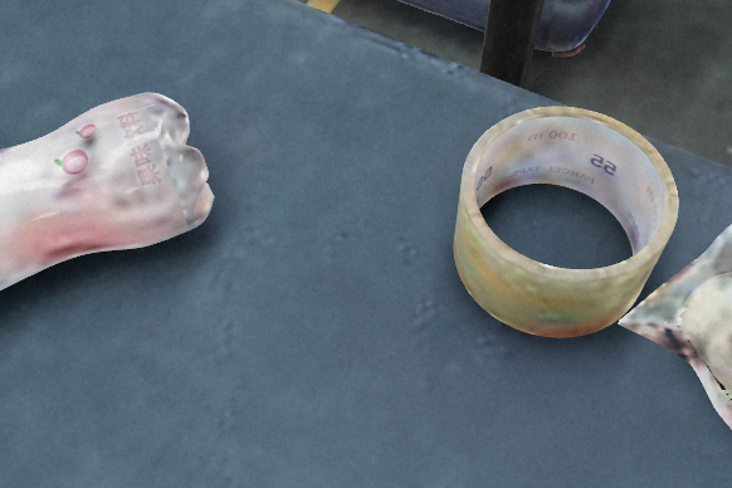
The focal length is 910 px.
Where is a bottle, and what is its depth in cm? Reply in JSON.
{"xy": [37, 188], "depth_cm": 38.1}
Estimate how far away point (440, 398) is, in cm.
39.1
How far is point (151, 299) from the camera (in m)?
0.418
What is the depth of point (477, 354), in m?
0.402
